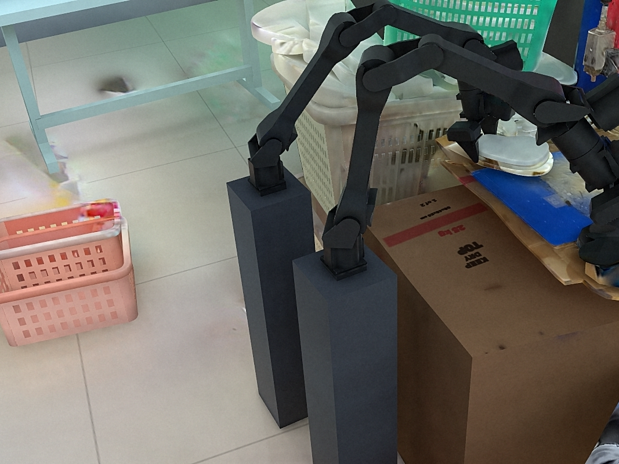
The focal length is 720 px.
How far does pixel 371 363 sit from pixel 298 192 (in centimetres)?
40.3

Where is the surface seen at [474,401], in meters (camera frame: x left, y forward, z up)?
(-0.298, 1.302, -0.305)

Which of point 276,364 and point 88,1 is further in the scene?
point 88,1

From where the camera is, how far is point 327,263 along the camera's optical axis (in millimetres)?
1287

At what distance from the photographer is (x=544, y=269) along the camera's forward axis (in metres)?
1.412

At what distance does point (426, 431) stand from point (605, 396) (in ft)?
1.219

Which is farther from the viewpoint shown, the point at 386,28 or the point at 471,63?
the point at 386,28

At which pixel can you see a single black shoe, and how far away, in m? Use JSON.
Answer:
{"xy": [597, 251], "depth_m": 1.232}

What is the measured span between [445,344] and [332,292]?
0.246 meters

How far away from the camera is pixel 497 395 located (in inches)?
51.62

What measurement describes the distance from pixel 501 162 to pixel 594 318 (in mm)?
379

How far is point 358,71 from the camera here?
105.6 cm

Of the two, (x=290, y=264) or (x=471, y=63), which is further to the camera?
(x=290, y=264)

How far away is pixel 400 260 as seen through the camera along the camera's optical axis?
4.826 feet

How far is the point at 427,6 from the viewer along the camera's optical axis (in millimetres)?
1593

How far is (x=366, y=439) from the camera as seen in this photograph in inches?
58.04

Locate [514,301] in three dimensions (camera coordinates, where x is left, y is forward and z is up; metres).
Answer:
(-0.382, 1.346, -0.129)

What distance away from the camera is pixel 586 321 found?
1288 mm
